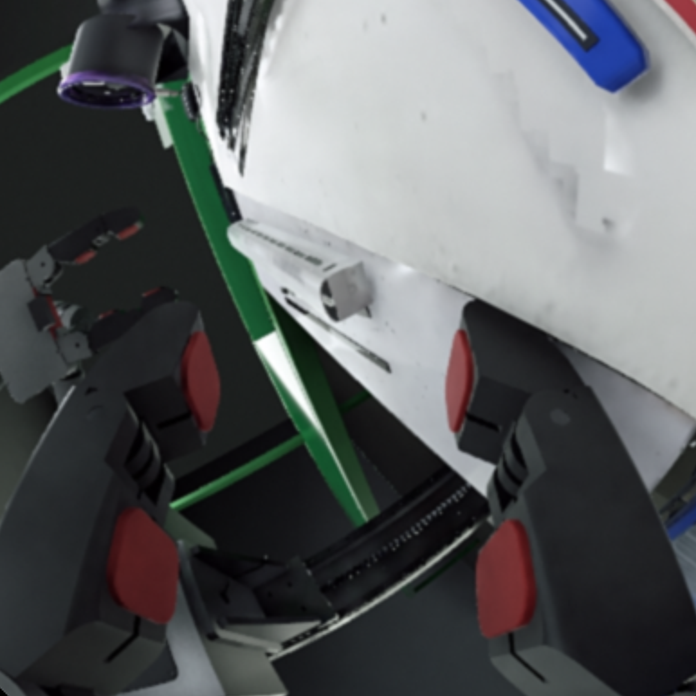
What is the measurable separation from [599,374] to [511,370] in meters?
0.04

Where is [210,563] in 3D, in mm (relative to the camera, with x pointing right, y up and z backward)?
(-201, -324, -443)

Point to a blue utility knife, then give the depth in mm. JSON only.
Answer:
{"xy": [586, 42], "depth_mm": 38}

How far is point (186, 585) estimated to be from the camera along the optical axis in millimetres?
366

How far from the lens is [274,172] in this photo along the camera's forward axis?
0.24 m

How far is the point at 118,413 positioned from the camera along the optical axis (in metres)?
0.09

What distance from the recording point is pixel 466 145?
92mm

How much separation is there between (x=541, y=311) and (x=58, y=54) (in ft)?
4.42

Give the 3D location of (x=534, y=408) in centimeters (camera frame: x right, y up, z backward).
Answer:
(5.0, -1.8, -8.8)

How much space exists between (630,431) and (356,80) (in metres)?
0.18

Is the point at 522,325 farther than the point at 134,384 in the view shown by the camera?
Yes

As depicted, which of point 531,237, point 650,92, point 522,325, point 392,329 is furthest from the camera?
point 392,329

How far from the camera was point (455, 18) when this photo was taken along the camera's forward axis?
0.07 metres

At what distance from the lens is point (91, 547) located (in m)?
0.06

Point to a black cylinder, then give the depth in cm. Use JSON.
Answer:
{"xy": [114, 54], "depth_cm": 21.4}

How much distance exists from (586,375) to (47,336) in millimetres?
553

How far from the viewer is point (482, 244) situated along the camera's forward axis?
11.1 centimetres

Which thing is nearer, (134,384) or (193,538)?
(134,384)

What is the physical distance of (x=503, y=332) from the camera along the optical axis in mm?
118
